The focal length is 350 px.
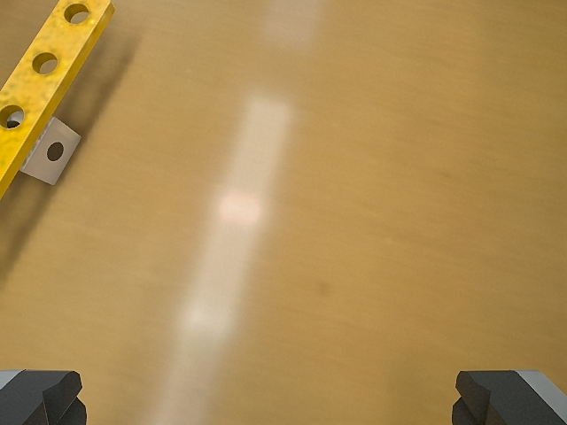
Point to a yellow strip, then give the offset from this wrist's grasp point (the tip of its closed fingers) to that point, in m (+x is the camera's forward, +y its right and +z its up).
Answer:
(73, 53), offset (0.093, -0.098, 0.115)

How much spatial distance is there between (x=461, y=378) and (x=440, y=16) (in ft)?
0.71

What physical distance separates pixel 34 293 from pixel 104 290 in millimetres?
34

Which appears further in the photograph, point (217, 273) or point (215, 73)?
point (215, 73)

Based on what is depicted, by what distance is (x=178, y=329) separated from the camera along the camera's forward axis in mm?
173

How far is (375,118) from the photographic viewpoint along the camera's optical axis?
0.20 m

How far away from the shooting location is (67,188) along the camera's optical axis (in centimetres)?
18.7

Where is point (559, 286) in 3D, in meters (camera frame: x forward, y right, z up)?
(0.180, 0.141, -0.038)

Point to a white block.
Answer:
[40, 159]

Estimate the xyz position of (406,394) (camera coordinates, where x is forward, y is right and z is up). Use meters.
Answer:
(0.169, 0.059, -0.087)

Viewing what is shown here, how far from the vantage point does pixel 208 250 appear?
18.2cm

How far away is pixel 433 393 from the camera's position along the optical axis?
0.555 ft

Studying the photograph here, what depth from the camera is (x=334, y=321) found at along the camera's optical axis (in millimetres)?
175

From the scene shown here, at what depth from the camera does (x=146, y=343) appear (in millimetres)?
172

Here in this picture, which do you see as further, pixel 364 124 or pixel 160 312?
pixel 364 124

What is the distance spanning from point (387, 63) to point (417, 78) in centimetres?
1.9

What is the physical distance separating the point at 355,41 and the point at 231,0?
7.9 centimetres

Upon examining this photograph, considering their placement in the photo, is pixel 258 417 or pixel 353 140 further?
pixel 353 140

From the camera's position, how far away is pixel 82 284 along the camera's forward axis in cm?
17.7
